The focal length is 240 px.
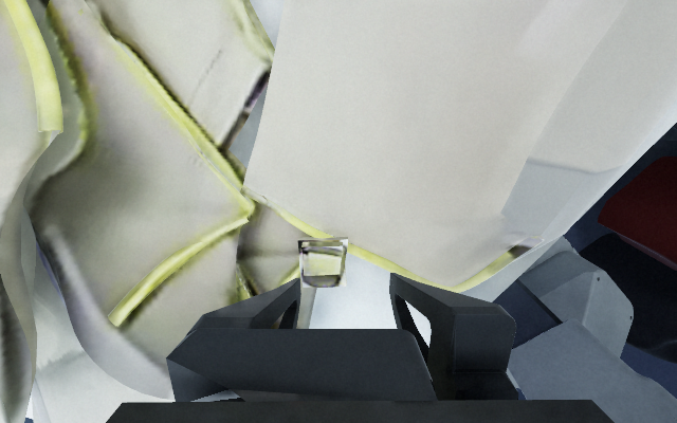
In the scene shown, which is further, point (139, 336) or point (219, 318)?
point (139, 336)

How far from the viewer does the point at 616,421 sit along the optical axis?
1.137 ft

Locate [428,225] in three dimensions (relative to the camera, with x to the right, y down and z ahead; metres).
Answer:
(0.066, 0.010, 0.173)

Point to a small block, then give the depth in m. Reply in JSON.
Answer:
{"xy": [322, 258], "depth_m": 0.208}

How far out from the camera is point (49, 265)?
0.421ft

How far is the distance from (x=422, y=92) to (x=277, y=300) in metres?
0.15

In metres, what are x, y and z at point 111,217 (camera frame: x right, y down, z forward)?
(-0.136, 0.004, 0.143)

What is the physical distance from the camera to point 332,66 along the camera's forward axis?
160 millimetres

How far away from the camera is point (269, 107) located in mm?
176

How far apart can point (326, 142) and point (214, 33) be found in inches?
4.17

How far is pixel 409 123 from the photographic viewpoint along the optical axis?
15.7 cm

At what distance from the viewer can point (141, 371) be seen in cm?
12.9

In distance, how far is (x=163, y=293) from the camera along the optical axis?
0.15 m

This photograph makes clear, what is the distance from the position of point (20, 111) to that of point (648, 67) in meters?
0.33

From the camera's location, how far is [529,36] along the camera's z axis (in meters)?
0.13

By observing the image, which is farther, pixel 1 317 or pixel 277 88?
pixel 277 88

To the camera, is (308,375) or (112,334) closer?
(308,375)

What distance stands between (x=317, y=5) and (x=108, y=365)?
0.794 ft
